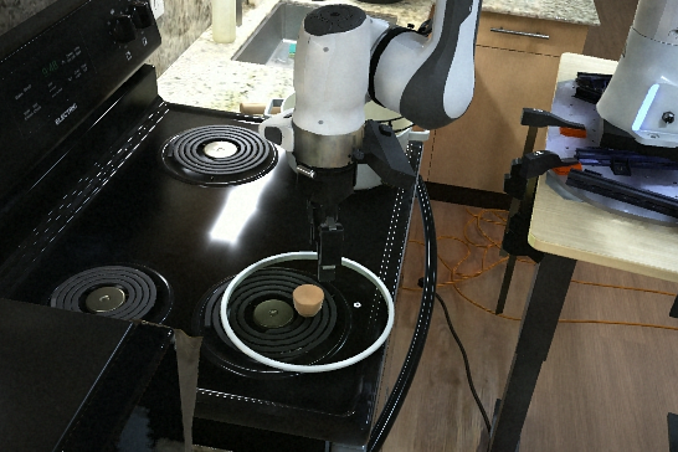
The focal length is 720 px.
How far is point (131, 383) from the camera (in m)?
0.565
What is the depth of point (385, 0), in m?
2.356
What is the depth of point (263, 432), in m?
0.915
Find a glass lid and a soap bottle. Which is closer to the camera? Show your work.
Glass lid: at (283, 294), depth: about 105.2 cm
Soap bottle: at (225, 29), depth: about 196.7 cm
Compare the depths: 105.2 < 196.7
Answer: glass lid
